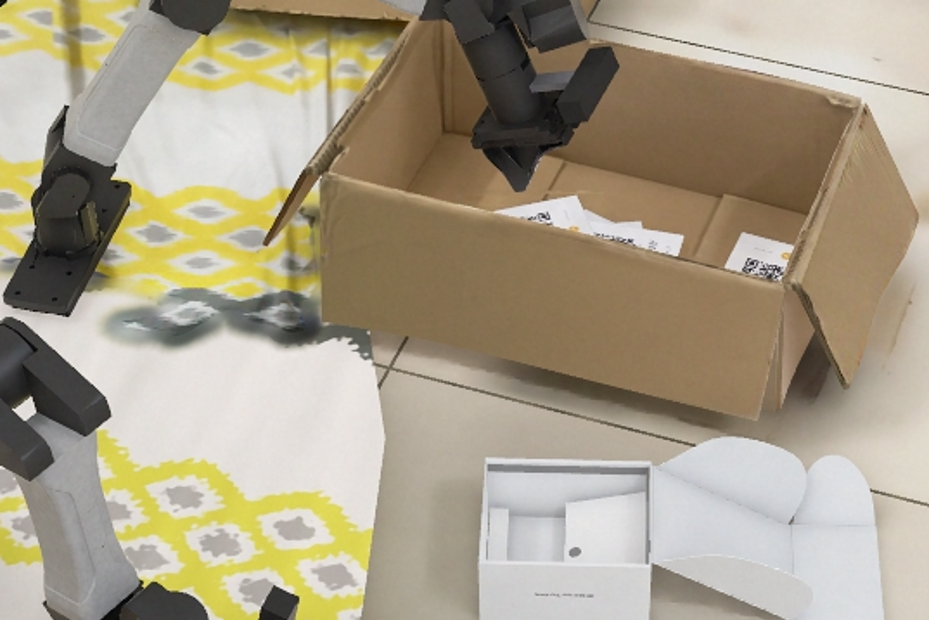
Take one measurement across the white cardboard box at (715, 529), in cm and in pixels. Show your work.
Physical size: about 36.9 cm
Opposite edges: (480, 529), (877, 529)
Size in the image = 877 - 480 = 397 px
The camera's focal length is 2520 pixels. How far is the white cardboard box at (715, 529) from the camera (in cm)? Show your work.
Distance from the camera = focal length * physical size / size in the image = 2520 * 36.9 / 397 = 234.2 cm
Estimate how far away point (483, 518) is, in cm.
226.0
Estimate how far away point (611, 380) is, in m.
2.430
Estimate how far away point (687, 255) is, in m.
2.613
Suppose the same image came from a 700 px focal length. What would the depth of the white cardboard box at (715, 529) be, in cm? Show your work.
Distance from the camera = focal length * physical size / size in the image = 700 * 36.9 / 397 = 65.1 cm
